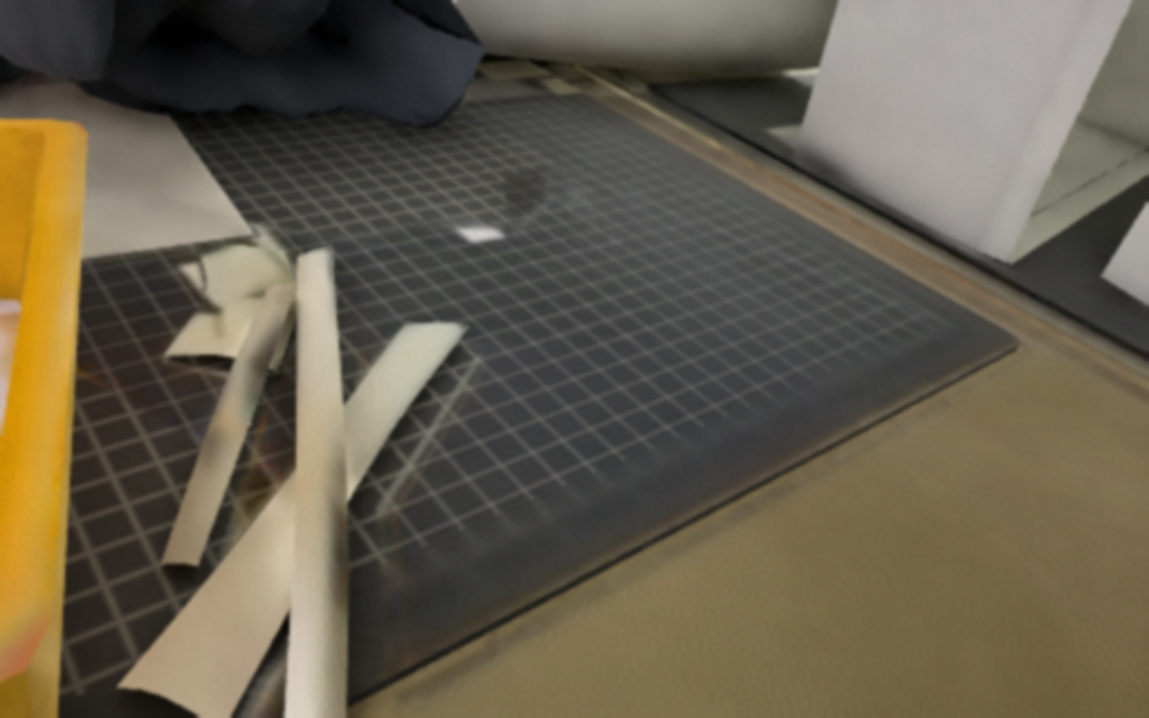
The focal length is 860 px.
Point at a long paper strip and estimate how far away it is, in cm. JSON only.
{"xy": [315, 640], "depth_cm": 16.4}
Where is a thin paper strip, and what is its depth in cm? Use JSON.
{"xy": [245, 398], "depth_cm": 21.8}
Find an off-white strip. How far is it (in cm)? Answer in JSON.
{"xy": [189, 651], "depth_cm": 16.0}
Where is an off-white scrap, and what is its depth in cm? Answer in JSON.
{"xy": [227, 288], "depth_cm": 26.1}
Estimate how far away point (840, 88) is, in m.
0.404
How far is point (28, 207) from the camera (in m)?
0.211
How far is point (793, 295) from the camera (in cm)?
31.7
